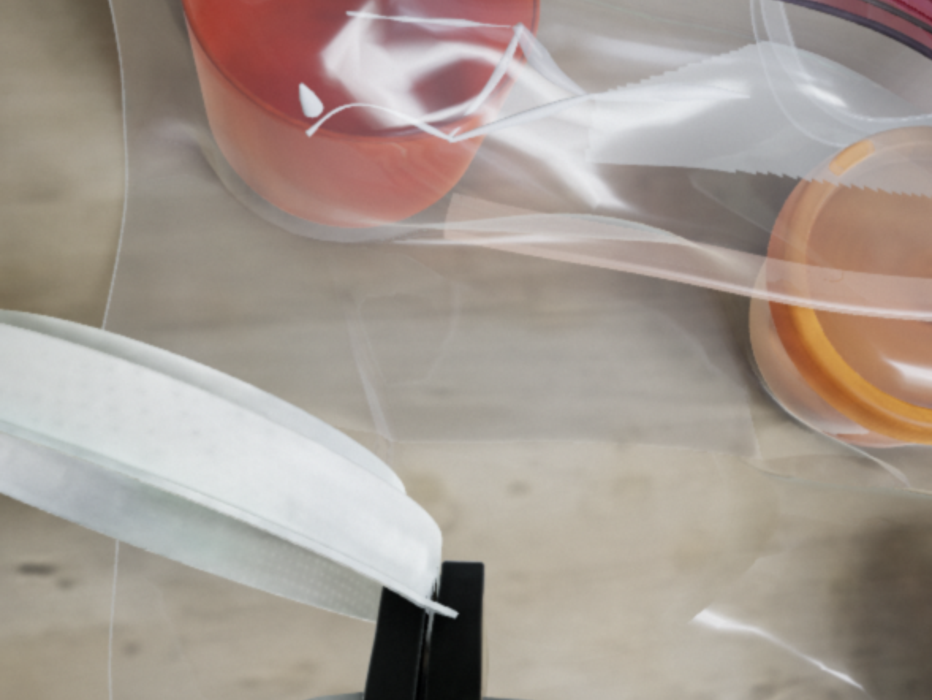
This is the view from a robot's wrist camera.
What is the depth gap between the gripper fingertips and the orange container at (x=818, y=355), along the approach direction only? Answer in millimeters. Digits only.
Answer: 85
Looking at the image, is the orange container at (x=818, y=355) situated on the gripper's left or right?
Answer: right
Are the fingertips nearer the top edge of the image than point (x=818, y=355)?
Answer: no
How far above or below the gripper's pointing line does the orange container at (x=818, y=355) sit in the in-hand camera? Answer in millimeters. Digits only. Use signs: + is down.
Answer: -3
